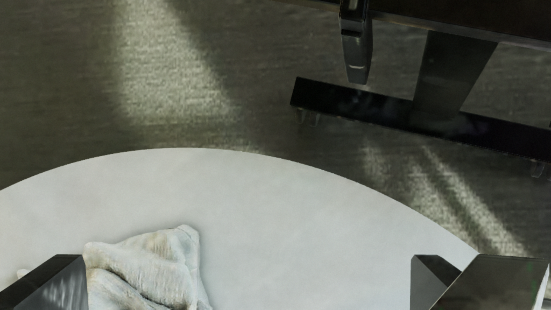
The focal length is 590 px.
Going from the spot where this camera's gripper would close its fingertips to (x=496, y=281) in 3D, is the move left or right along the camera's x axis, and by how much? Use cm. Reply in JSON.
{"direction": "right", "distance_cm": 3.2}

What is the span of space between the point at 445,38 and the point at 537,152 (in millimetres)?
519

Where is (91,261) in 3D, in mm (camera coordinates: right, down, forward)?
(-189, 109, 602)

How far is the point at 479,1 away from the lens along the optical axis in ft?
1.538

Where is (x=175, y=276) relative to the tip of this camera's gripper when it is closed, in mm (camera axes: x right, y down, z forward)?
(-92, 88, 439)

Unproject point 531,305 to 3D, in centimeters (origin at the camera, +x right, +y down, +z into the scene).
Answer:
(2.6, 1.5, 6.0)

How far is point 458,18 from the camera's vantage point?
47.0 centimetres

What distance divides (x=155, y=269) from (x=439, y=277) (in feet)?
1.639

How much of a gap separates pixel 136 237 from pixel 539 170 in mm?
925

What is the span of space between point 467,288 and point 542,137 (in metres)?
1.238

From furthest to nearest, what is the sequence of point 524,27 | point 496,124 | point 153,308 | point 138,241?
point 496,124, point 138,241, point 153,308, point 524,27

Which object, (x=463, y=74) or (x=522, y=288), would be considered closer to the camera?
(x=522, y=288)

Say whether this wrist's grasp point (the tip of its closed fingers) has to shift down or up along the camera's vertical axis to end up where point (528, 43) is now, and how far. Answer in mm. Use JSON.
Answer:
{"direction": "up", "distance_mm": 121}

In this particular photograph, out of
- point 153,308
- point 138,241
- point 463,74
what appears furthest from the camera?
point 463,74

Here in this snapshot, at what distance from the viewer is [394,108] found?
1248 mm

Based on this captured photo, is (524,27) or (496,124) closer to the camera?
(524,27)

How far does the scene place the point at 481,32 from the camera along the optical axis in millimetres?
472

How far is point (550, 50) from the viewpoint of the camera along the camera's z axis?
18.61 inches

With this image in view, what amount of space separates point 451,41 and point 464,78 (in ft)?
0.540

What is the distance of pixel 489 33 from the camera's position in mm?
471

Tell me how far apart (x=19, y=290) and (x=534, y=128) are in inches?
48.70

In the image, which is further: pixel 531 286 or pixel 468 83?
pixel 468 83

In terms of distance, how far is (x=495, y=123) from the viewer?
1.209m

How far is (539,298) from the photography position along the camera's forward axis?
6.3cm

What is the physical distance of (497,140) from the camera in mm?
1203

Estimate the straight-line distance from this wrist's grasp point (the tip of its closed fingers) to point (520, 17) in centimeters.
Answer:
40.6

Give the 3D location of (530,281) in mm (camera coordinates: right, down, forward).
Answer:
(30, 15, 69)
